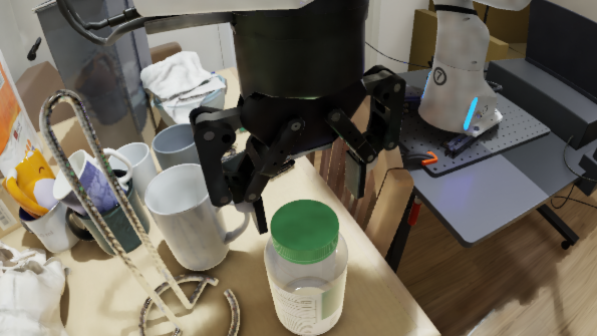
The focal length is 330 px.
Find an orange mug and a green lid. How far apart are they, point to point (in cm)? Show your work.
Orange mug: at (39, 176), depth ~ 38.4 cm
Green lid: at (299, 219), depth ~ 28.3 cm
Gap across the image ~ 40.2 cm
Depth gap = 38.4 - 28.3 = 10.1 cm
Straight-line distance = sqrt(gap across the image**2 + depth gap**2) = sqrt(40.2**2 + 10.1**2) = 41.4 cm
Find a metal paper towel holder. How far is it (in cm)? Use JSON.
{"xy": [72, 98], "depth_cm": 17.6}
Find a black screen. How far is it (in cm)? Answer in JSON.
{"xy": [596, 48], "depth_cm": 62.7}
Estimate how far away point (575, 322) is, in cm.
104.4
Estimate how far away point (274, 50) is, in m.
0.146
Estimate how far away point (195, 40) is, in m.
1.507
